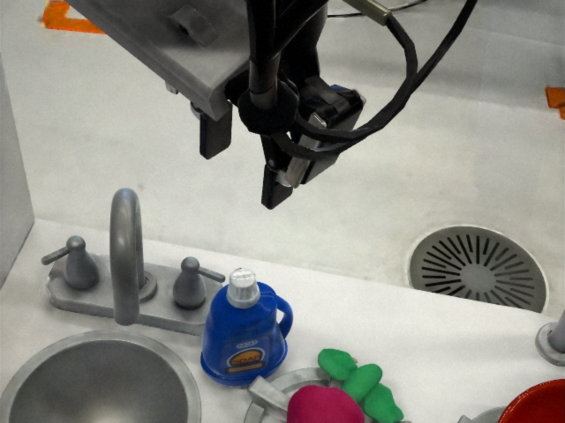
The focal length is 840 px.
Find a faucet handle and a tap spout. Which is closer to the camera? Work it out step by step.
Faucet handle: at (184, 294), depth: about 72.9 cm
Tap spout: at (129, 218), depth: about 61.5 cm
Compare the depths: 61.5 < 72.9
Closer to the camera: tap spout
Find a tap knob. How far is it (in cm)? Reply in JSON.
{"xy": [76, 265], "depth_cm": 72.9}
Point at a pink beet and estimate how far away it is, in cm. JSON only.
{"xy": [312, 402], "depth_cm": 64.4}
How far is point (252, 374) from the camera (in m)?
0.70
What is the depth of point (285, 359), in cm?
73.5
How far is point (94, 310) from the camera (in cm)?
74.2
